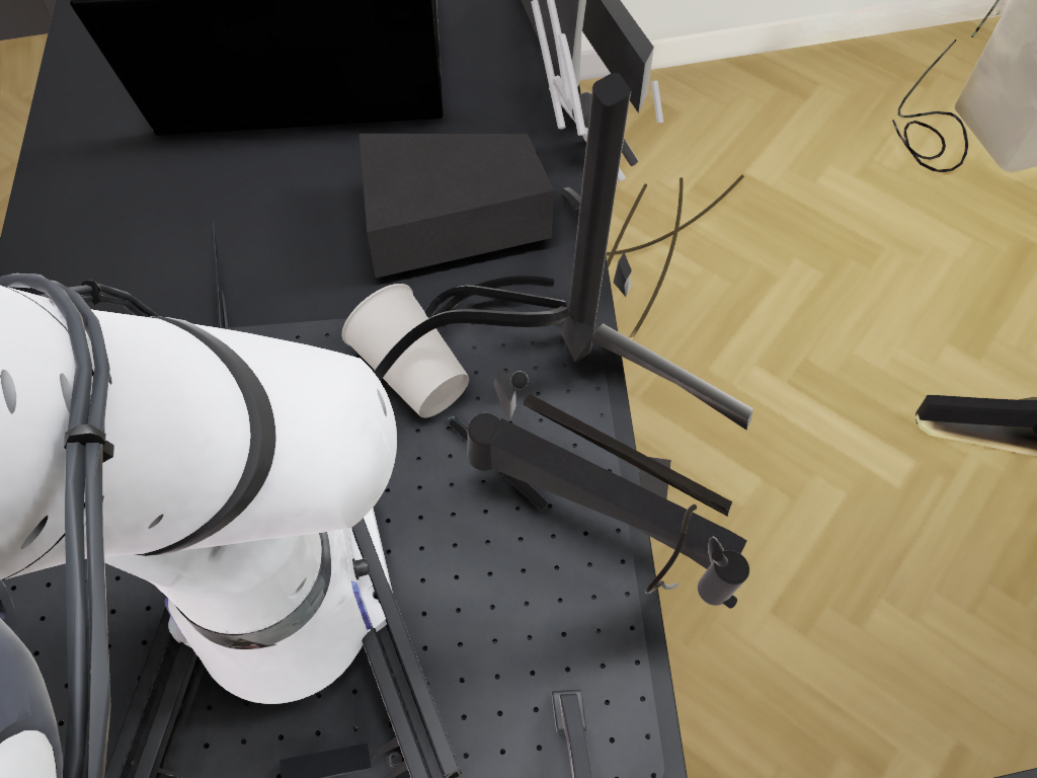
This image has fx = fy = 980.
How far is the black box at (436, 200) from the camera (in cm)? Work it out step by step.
Real size: about 19.1 cm
Opposite edges: (364, 206), (553, 191)
Size in the image = sqrt((553 - 364)^2 + (206 - 191)^2) = 190 px
Depth = focal length * real size / size in the image = 980 * 19.1 / 190 = 98.5 cm
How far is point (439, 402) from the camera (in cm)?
96.3
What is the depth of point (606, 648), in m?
0.847
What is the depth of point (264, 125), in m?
1.150
